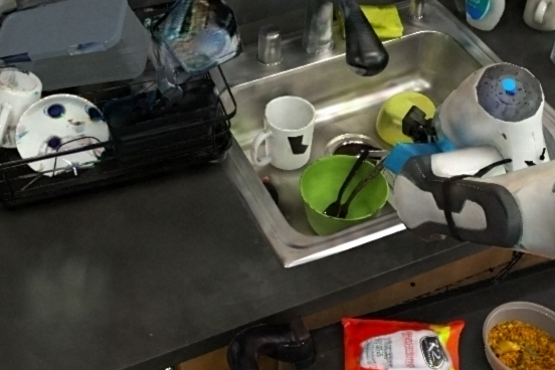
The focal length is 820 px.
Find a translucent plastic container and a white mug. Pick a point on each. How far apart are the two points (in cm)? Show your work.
Translucent plastic container: at (100, 35), depth ≈ 120.8 cm
White mug: at (296, 144), depth ≈ 141.8 cm
Difference across the image ≈ 35.1 cm
Depth difference = 141.8 − 120.8 = 21.0 cm
Straight-line distance = √(difference across the image² + depth difference²) = √(35.1² + 21.0²) = 40.9 cm
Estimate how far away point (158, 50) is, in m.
1.34
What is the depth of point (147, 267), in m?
1.17
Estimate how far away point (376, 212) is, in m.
1.29
